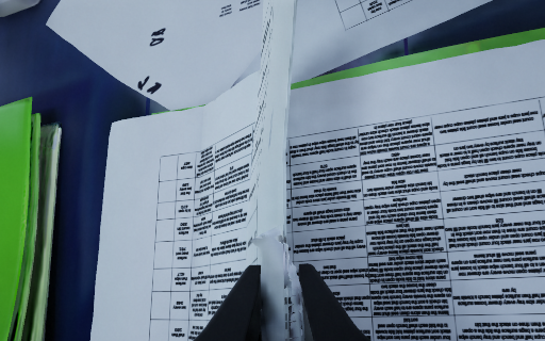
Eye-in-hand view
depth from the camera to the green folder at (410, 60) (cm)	30.8
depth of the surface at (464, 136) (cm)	28.2
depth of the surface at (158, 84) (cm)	38.5
